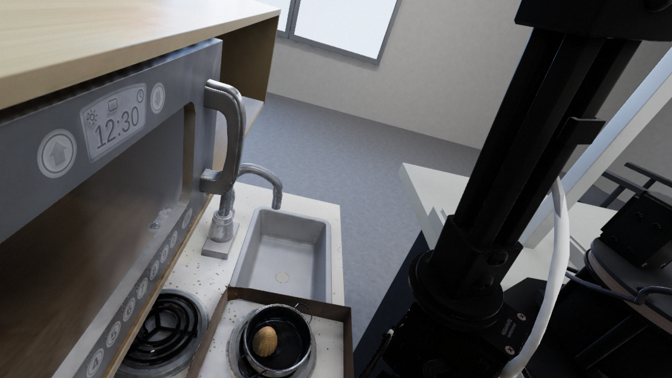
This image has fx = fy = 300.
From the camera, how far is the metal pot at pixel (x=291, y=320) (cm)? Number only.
46.3
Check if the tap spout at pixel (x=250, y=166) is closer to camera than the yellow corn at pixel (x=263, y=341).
No.
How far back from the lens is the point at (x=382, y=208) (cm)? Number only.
199.4
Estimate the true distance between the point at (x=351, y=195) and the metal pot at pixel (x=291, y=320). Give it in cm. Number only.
157.9
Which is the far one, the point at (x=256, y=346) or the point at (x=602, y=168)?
point at (x=256, y=346)
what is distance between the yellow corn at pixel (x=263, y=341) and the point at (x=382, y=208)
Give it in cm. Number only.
164.4
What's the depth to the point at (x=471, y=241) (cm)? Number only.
13.0
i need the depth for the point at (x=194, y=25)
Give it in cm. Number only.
18.3
